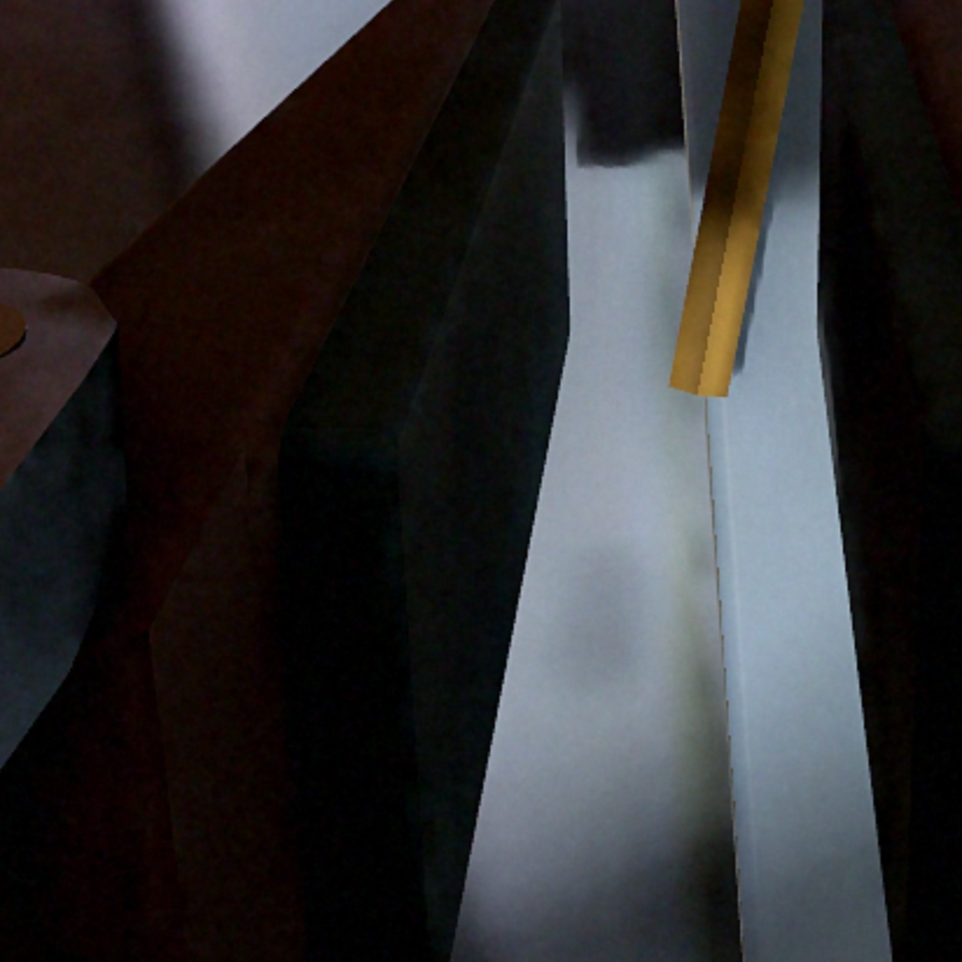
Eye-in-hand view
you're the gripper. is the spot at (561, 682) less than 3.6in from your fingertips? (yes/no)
Yes

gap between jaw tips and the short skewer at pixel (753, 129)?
Something like 14mm.

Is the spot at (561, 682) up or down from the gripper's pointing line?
Go down.

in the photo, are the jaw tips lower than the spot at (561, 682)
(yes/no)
No.

